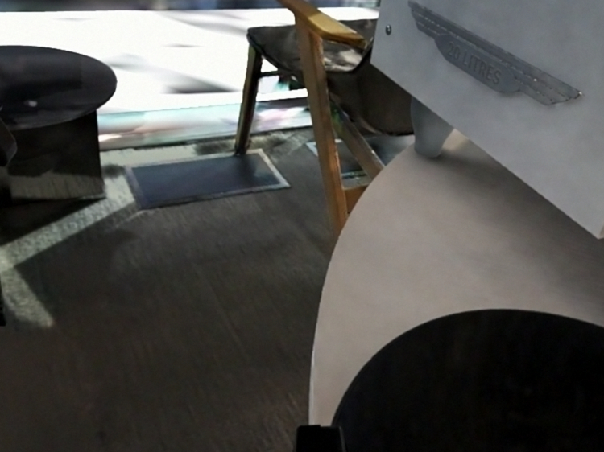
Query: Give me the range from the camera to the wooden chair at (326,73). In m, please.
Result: About 1.48 meters.
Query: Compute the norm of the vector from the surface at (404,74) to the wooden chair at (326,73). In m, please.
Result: About 1.06 meters.
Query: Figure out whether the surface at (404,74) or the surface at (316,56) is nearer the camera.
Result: The surface at (404,74).
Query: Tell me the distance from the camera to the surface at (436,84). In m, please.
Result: About 0.42 meters.
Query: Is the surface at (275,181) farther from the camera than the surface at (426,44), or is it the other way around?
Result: The surface at (275,181).
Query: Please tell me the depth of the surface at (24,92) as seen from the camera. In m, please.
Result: About 1.34 meters.
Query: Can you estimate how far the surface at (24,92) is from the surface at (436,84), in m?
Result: About 1.17 meters.
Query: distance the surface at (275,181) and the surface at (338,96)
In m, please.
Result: About 0.46 meters.
